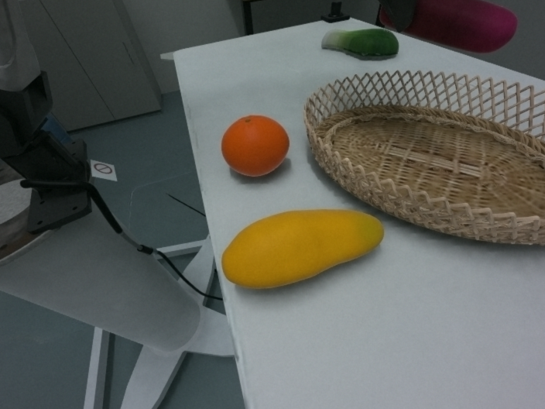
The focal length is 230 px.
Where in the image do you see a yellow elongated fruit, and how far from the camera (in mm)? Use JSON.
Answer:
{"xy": [311, 233], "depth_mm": 169}

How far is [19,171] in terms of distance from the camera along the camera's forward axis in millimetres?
285

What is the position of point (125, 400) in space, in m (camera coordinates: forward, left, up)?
(0.652, 0.435, -0.579)

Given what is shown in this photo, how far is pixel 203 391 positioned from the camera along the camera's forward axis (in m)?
0.747

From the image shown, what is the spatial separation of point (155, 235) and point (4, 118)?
3.404 ft

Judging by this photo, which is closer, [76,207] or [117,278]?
[76,207]

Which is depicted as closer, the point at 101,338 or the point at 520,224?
the point at 520,224

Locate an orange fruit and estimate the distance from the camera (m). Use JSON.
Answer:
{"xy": [262, 142], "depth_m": 0.243}

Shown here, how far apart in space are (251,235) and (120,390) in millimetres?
993

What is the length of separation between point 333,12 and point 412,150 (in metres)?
0.707

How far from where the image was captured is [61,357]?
0.831 metres

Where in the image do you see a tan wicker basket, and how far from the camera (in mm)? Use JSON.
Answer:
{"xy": [487, 188], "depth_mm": 248}

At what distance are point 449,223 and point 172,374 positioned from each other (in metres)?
0.854

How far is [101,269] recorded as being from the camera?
379 millimetres

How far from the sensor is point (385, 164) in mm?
283

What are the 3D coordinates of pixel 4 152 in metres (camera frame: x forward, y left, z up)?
(0.249, 0.307, 0.060)

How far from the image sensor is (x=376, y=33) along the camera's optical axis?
50.0 cm

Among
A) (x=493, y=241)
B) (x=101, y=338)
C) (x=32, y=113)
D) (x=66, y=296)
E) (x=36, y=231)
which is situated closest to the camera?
(x=493, y=241)

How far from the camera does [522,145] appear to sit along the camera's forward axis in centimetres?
27.8

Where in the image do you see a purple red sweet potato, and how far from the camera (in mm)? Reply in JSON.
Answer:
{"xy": [461, 18], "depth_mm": 189}

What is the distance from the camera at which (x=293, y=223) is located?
0.171 metres
